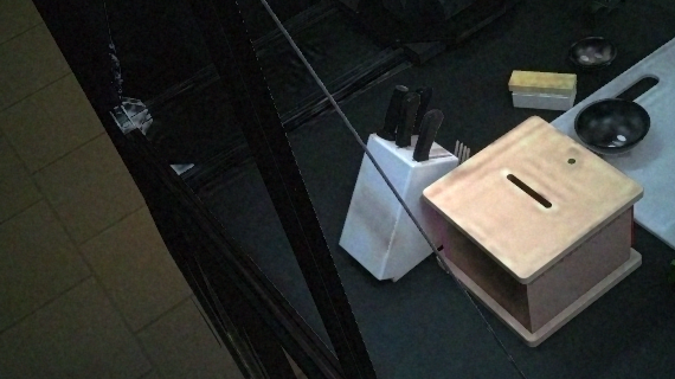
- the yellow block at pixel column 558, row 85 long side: 7.9 centimeters
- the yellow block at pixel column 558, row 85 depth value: 105.9 centimeters
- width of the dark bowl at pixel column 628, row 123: 8.0 centimeters
